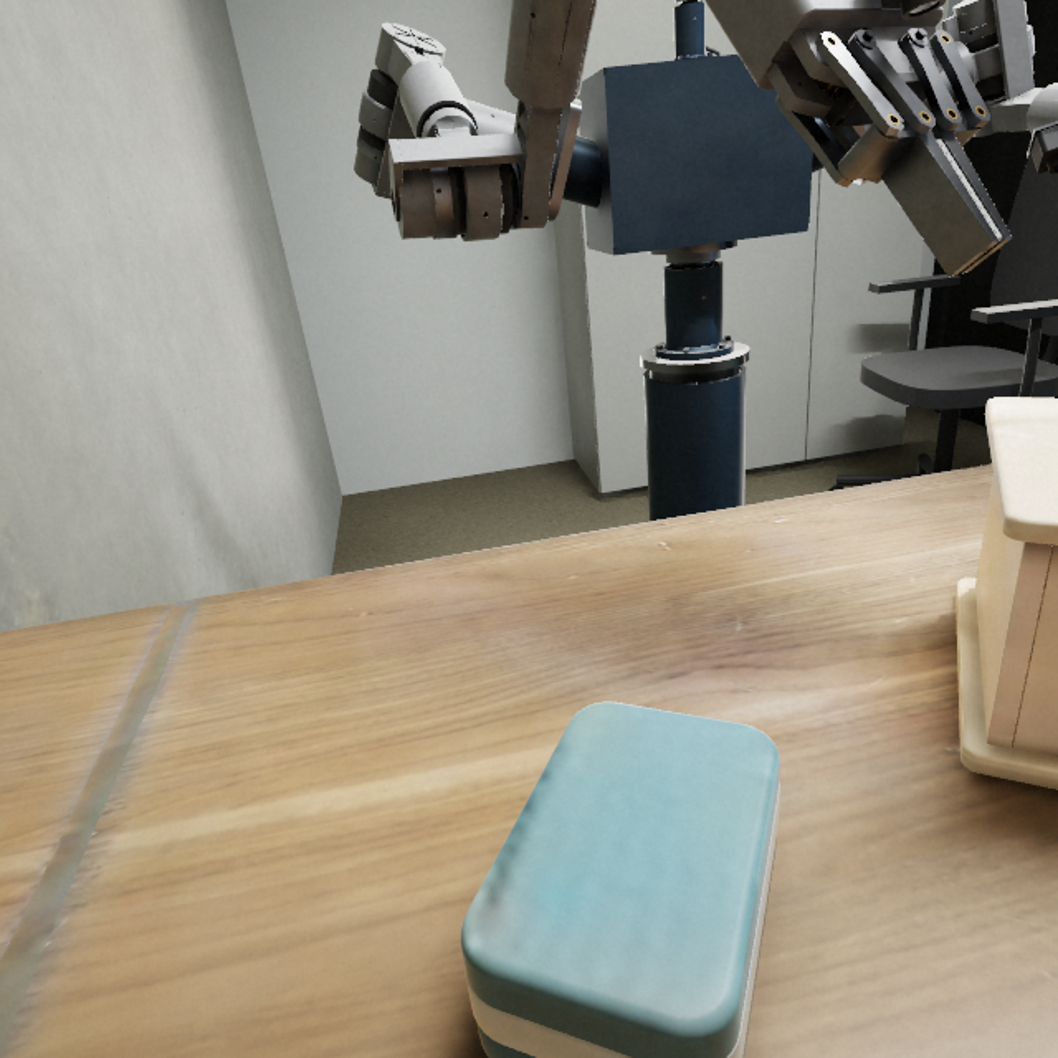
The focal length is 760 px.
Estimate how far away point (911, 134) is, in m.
0.327
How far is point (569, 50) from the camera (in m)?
0.514
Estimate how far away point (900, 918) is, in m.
0.247
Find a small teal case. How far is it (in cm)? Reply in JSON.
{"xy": [607, 924], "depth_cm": 20.3}
